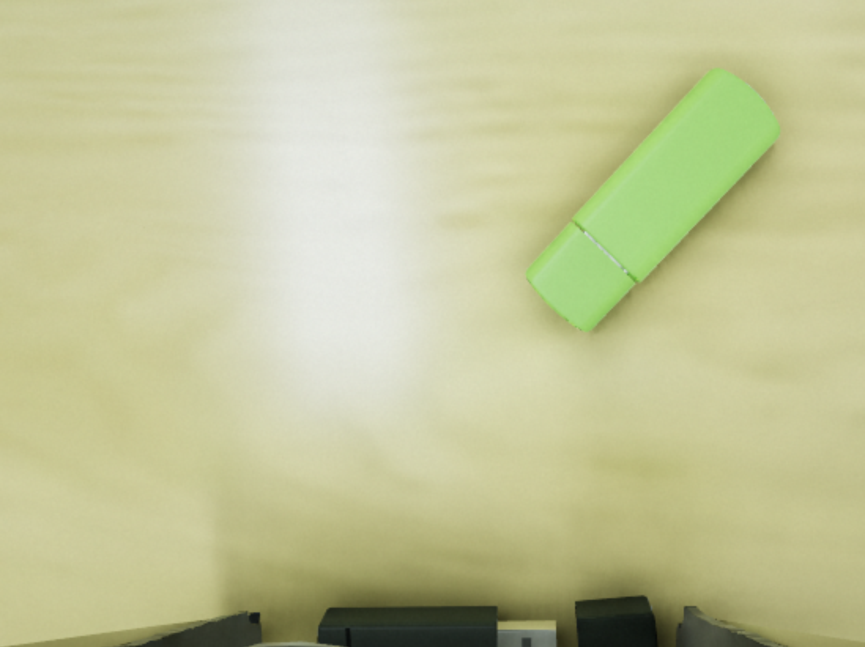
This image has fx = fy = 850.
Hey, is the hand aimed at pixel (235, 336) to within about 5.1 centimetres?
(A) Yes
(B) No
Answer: (B) No
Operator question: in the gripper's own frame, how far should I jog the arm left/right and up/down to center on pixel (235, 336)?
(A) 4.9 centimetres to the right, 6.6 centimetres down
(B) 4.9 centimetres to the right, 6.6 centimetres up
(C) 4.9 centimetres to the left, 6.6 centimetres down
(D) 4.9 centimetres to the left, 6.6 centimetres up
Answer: (D) 4.9 centimetres to the left, 6.6 centimetres up
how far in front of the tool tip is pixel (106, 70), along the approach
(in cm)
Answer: 0.7 centimetres
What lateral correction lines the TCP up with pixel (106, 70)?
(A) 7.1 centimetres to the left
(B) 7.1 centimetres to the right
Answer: (A) 7.1 centimetres to the left
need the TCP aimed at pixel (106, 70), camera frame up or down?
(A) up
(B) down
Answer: (A) up
